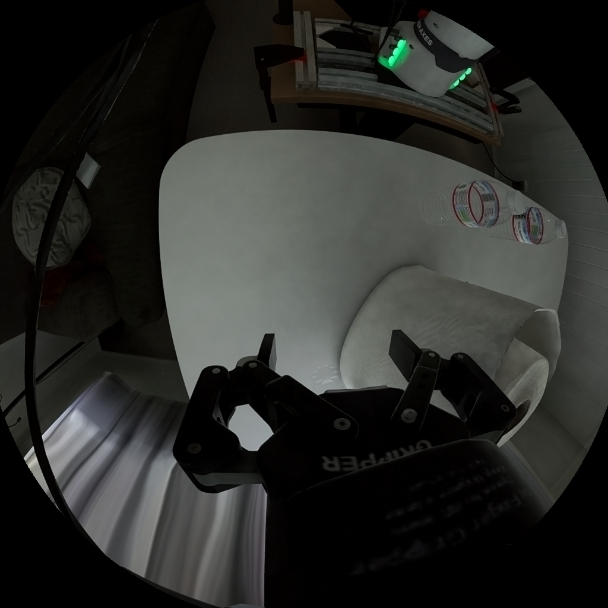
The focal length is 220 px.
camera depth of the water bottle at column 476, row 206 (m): 0.189
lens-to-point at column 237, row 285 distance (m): 0.355
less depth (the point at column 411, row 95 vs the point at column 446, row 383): point at column 446, row 383
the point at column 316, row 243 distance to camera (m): 0.340
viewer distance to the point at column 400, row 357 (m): 0.137
